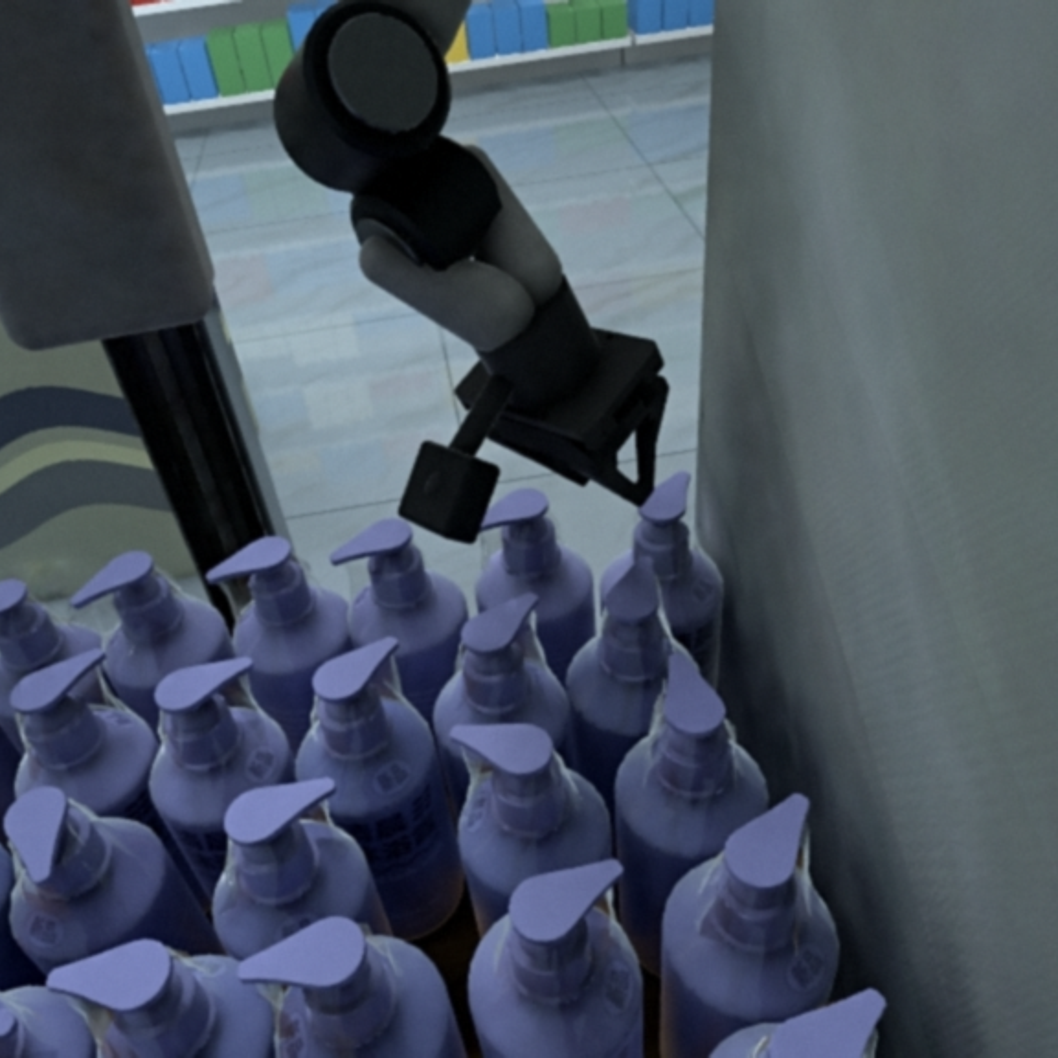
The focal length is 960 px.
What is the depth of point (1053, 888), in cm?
28.8
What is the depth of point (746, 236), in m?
0.48
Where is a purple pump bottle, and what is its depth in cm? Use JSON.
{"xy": [568, 945], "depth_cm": 39.9}
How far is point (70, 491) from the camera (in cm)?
170.3
